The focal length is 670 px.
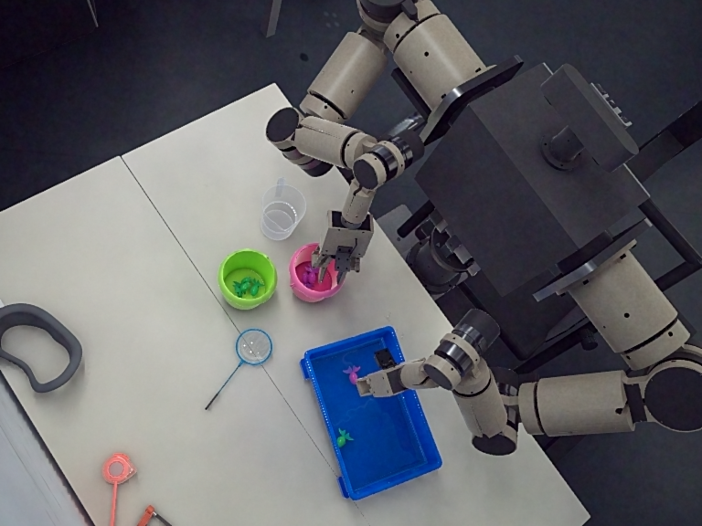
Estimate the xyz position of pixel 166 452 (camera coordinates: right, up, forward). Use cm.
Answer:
(-35.1, -36.2, 127.4)

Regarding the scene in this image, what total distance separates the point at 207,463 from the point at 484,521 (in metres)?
0.579

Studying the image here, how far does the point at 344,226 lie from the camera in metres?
1.157

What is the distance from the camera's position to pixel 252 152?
5.000 feet

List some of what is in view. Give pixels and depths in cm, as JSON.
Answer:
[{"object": "green bucket", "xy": [257, 260], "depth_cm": 137.9}, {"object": "tape measure", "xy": [113, 472], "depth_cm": 121.3}, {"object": "blue fish net", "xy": [249, 342], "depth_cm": 137.2}]

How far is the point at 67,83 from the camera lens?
7.509ft

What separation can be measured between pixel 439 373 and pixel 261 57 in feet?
6.117

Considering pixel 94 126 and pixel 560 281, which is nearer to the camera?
pixel 560 281

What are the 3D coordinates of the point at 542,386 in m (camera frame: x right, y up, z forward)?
(0.321, -0.208, 1.119)

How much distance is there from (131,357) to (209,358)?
15.2cm

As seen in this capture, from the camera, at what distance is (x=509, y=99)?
1.073 metres

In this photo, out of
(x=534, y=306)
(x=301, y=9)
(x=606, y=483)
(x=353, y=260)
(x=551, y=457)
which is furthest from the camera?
(x=301, y=9)

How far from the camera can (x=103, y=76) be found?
2.330 m

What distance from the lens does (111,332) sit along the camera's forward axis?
4.335 ft

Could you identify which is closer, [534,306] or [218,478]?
[218,478]

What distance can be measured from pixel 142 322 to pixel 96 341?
93mm

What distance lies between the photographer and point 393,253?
5.003 ft

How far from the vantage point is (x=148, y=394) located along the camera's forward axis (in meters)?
1.300
